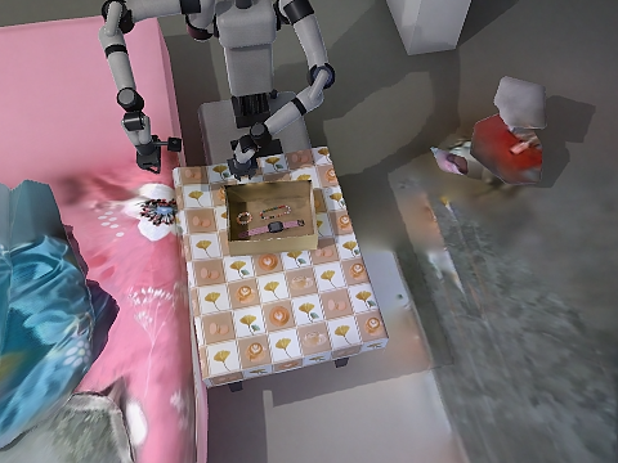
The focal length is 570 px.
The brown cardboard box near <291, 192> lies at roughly 2.10 m from the camera.
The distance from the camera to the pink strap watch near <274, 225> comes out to 2.06 m.
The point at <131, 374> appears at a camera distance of 1.77 m.
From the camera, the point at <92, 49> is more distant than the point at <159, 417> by 0.70 m.
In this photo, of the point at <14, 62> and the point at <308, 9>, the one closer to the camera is the point at <308, 9>.
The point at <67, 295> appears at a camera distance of 1.83 m.
